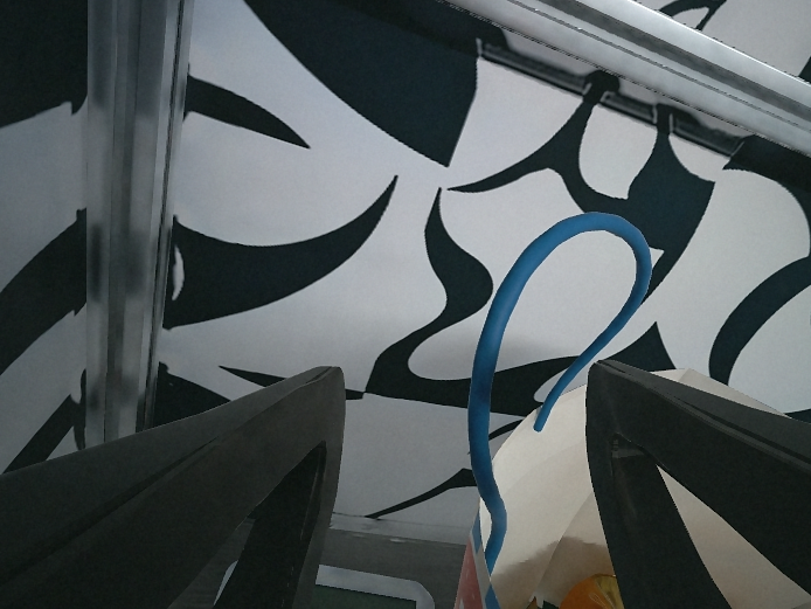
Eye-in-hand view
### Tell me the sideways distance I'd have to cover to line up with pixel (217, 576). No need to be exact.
16 centimetres to the left

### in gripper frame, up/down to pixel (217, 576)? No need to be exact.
25 centimetres down

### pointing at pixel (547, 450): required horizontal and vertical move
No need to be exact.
4 centimetres to the right / 10 centimetres down

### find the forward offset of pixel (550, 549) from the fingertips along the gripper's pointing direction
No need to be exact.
15 centimetres

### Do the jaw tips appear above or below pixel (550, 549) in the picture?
above

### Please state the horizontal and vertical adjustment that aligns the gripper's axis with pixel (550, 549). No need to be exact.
7 centimetres to the right / 23 centimetres down

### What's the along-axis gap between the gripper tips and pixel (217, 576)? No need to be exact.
15 centimetres

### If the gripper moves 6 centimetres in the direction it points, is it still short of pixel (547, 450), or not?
yep

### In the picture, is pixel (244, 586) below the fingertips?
yep

